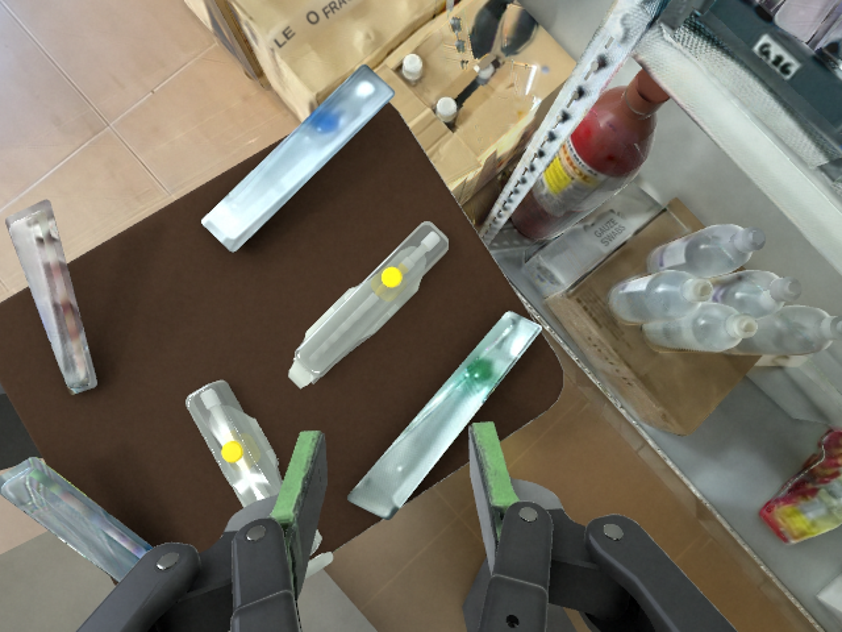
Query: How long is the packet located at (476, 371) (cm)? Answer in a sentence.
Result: I'd guess 14.1 centimetres.
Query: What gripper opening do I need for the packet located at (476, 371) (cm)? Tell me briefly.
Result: About 2.4 centimetres.
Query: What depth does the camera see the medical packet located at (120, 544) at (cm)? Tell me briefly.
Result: Looks like 23.2 centimetres.
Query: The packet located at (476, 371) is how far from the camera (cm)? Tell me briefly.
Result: Approximately 24.6 centimetres.
